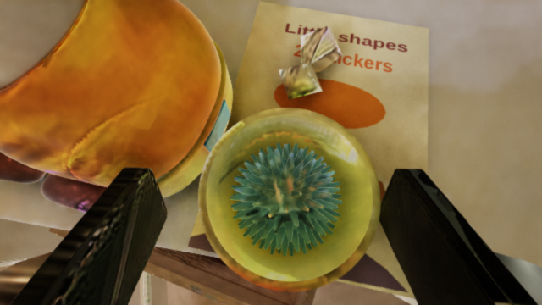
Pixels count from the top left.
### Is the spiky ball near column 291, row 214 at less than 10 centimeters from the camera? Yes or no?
yes

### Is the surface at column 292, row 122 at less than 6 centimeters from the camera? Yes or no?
no

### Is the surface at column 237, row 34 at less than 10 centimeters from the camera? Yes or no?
no

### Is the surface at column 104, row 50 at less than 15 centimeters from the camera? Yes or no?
yes

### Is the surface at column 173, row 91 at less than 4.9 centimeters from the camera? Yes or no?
no

